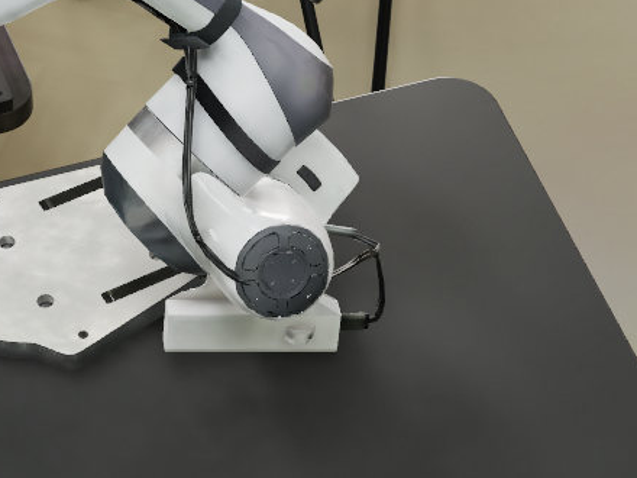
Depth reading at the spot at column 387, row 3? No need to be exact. 327 cm
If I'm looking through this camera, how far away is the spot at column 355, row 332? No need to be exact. 199 cm
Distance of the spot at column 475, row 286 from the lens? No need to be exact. 203 cm
